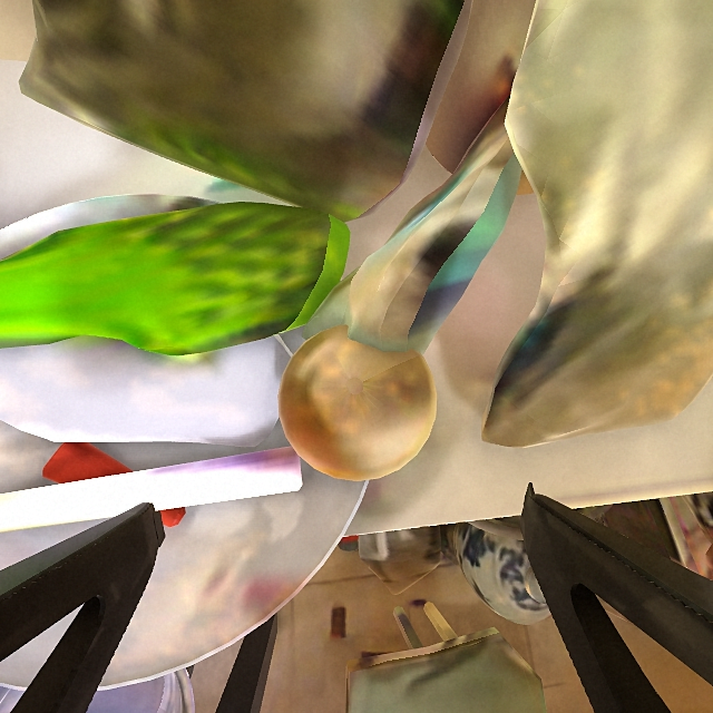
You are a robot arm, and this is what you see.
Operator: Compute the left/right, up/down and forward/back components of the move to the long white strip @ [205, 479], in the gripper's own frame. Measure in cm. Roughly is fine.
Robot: You'd move 6cm to the left, 2cm down and 4cm forward.
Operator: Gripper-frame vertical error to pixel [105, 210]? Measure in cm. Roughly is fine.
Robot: The up/down offset of pixel [105, 210] from the tool axis, in the tool frame, is 8cm up.
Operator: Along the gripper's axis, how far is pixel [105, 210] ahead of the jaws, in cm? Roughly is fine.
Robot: About 9cm along the axis.
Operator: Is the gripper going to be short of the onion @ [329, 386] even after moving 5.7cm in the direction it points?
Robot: Nope
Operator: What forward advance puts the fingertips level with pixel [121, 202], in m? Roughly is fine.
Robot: Pixel [121, 202]: 0.10m.
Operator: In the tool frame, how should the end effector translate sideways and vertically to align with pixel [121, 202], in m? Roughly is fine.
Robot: The sideways and vertical offset from the gripper's axis to pixel [121, 202] is 0.10m to the left and 0.09m up.
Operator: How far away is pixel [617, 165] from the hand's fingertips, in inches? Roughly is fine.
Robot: 5in, roughly.
